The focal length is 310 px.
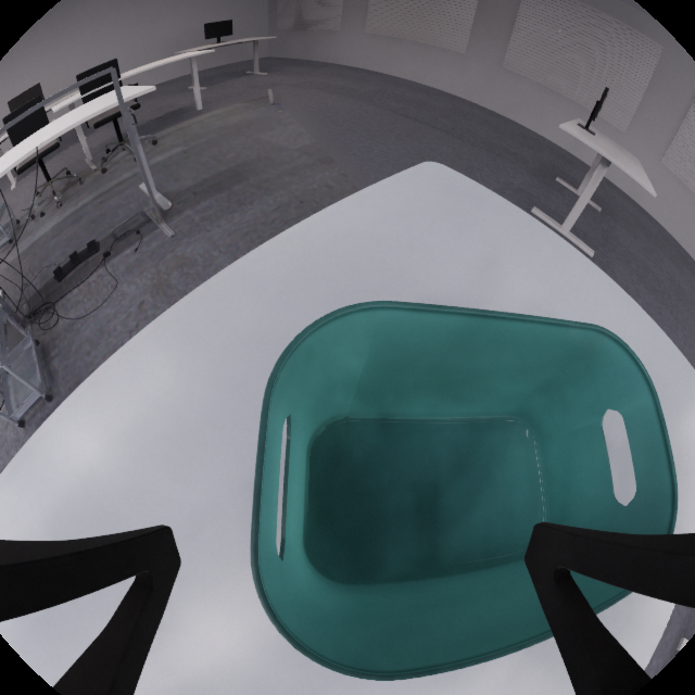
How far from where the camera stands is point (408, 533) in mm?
220

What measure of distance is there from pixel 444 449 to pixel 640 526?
0.184 meters

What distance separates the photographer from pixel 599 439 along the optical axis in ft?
0.607

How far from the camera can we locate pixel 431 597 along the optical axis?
0.493 feet

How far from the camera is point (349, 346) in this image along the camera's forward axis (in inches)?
6.85

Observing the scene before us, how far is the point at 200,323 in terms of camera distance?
0.306m

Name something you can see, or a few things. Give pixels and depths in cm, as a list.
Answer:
- teal plastic storage box (420, 488): 24.0 cm

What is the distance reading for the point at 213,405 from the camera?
0.263 m

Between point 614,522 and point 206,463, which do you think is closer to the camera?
point 614,522

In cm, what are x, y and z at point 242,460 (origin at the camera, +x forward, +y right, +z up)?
(24.2, -8.9, -9.6)

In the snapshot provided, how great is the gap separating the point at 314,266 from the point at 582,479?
0.358 metres

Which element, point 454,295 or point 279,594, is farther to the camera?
point 454,295

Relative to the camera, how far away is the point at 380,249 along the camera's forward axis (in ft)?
1.265

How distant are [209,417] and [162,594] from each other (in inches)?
8.65

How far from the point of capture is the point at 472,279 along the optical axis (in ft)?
1.231

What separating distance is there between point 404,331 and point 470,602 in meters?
0.172

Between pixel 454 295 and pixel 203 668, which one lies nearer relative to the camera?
pixel 203 668

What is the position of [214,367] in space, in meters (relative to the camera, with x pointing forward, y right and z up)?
(0.283, -0.129, -0.020)
